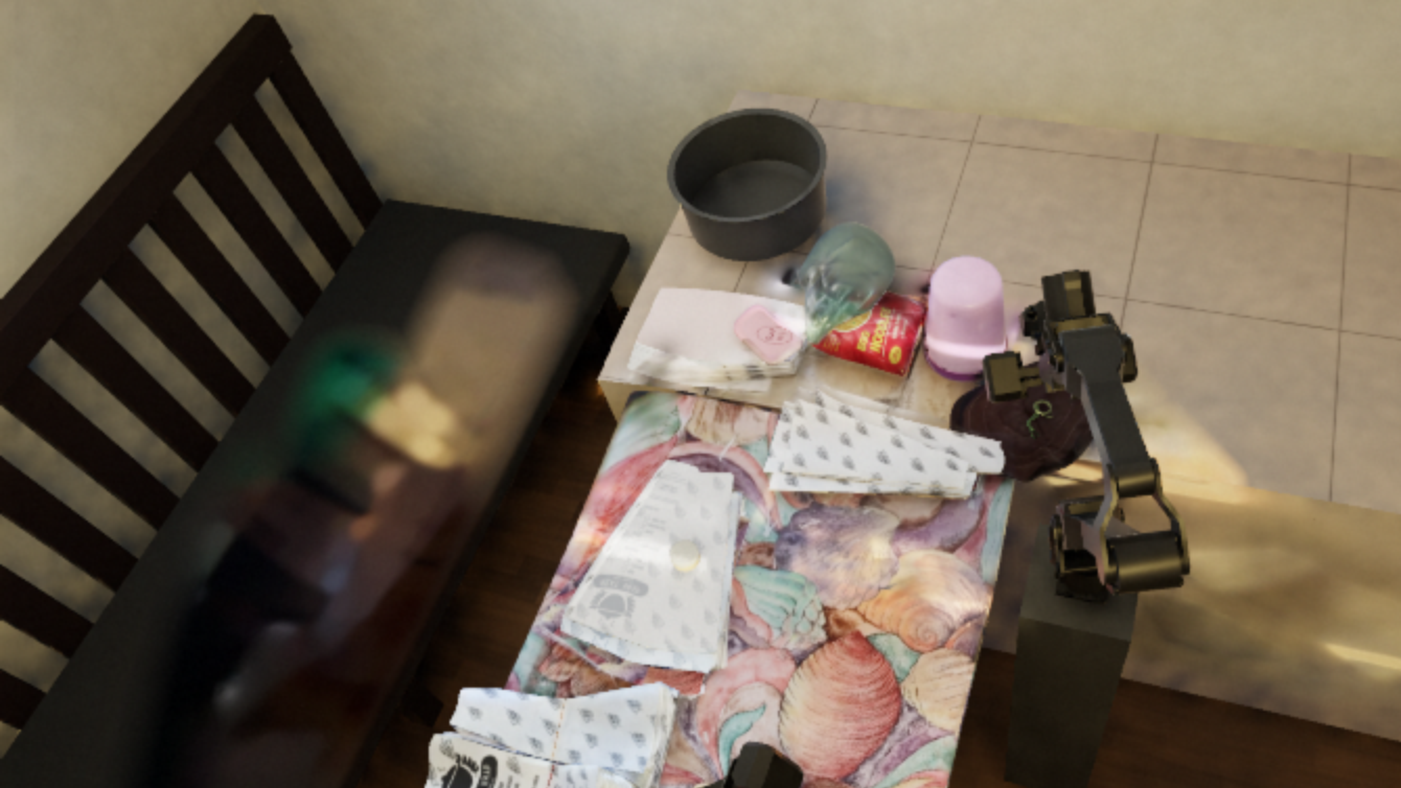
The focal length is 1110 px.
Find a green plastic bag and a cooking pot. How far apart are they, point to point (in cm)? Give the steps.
Green plastic bag: at (847, 258), depth ≈ 169.2 cm
Cooking pot: at (753, 176), depth ≈ 192.3 cm
Offset across the image ≈ 23.2 cm
Depth offset = 192.3 − 169.2 = 23.1 cm
Total distance = √(offset across the image² + depth offset²) = √(23.2² + 23.1²) = 32.7 cm
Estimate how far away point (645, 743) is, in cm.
135.1
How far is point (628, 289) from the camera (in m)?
2.71
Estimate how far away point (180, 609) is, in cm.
203.6
